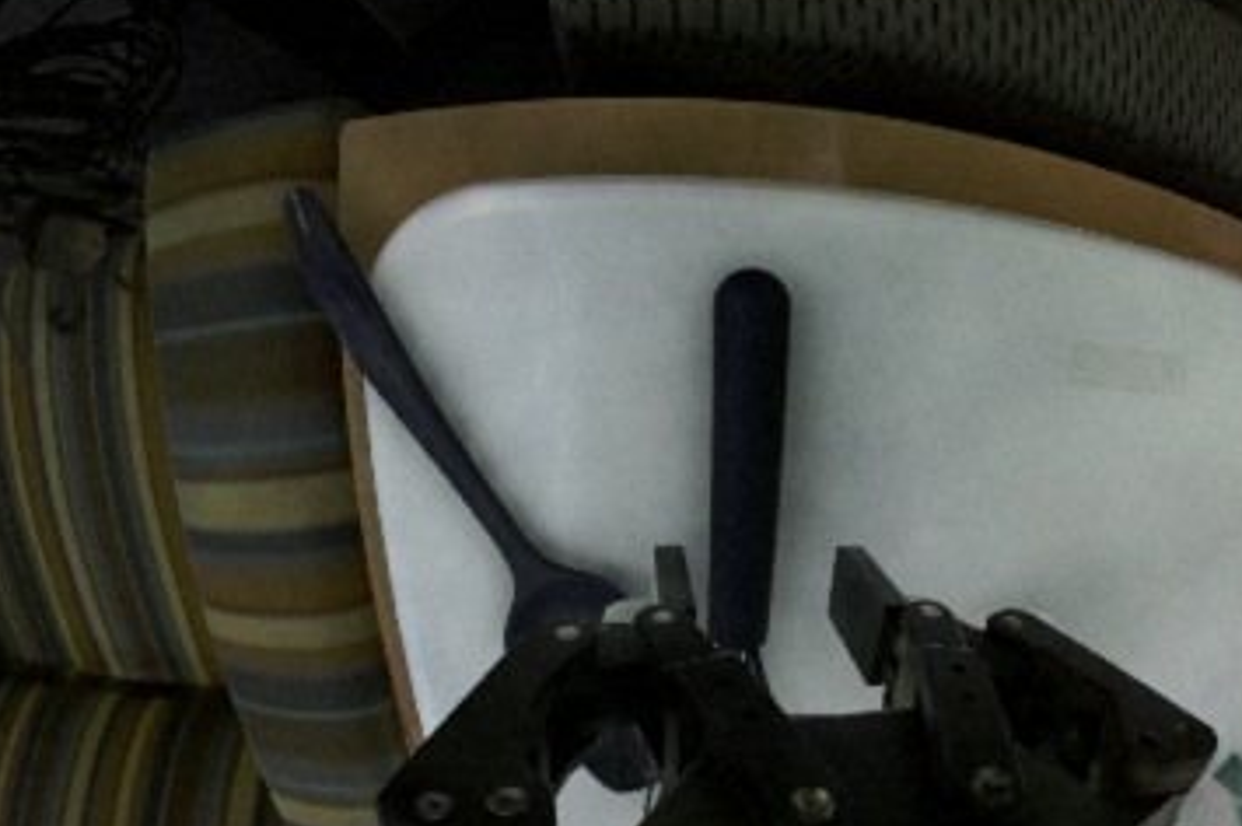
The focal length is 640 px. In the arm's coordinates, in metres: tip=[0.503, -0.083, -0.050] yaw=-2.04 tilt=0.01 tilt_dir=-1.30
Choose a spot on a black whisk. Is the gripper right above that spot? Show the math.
Black whisk: pixel (746, 306)
Spot straight below the gripper: (739, 540)
Gap right in the image ≈ -0.002 m
Gap up in the image ≈ 0.071 m
Image right, in the arm's axes = (cos(yaw), sin(yaw)) = (cos(-2.04), sin(-2.04)) = (-0.452, -0.892)
Image up, in the arm's axes = (-sin(yaw), cos(yaw)) = (0.892, -0.452)
Move = gap right · image right + gap up · image up = -0.002 · (-0.452, -0.892) + 0.071 · (0.892, -0.452) = (0.064, -0.030) m
New position = tip + move = (0.503, -0.083) + (0.064, -0.030) = (0.567, -0.113) m
Distance to move = √(0.064² + (-0.030)²) = 0.071 m
Lined up (within 0.02 m)? 0.071 ≥ 0.02, so no
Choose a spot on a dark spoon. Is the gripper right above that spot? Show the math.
Dark spoon: pixel (313, 222)
Spot straight below the gripper: (739, 540)
Gap right in the image ≈ -0.143 m
Gap up in the image ≈ 0.100 m
Image right, in the arm's axes = (cos(yaw), sin(yaw)) = (cos(-2.04), sin(-2.04)) = (-0.452, -0.892)
Image up, in the arm's axes = (-sin(yaw), cos(yaw)) = (0.892, -0.452)
Move = gap right · image right + gap up · image up = -0.143 · (-0.452, -0.892) + 0.100 · (0.892, -0.452) = (0.154, 0.082) m
New position = tip + move = (0.503, -0.083) + (0.154, 0.082) = (0.657, -0.001) m
Distance to move = √(0.154² + 0.082²) = 0.174 m
Lined up (within 0.02 m)? 0.174 ≥ 0.02, so no
